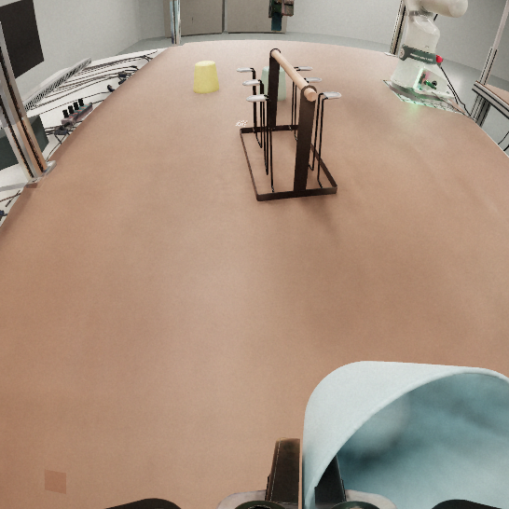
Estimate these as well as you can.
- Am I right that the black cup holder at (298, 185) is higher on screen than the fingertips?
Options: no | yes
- yes
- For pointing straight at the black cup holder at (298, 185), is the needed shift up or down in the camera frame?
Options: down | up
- up
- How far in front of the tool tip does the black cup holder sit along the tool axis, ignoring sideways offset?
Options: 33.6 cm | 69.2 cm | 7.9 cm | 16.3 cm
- 33.6 cm
